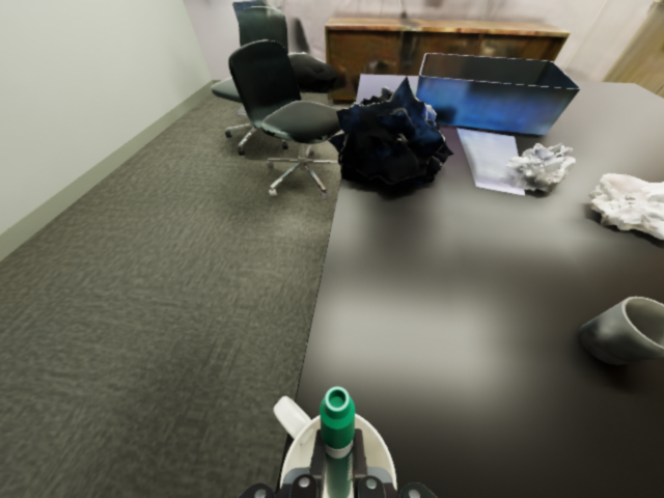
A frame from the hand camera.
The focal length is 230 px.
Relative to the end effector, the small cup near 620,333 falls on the right.
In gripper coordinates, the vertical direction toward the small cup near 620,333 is up.
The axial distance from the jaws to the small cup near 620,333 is 5.6 in.
